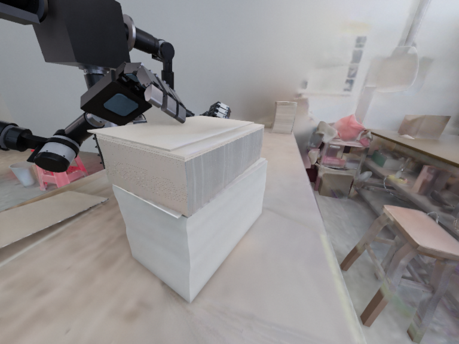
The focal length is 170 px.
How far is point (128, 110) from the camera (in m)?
0.427
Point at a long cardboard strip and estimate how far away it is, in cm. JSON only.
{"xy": [49, 210], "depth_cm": 47.9}
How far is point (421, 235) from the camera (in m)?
0.797
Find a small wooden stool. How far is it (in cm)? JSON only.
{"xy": [410, 238], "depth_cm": 77.8}
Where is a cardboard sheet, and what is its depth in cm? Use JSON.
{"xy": [167, 141], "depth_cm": 24.1}
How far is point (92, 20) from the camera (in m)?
0.704
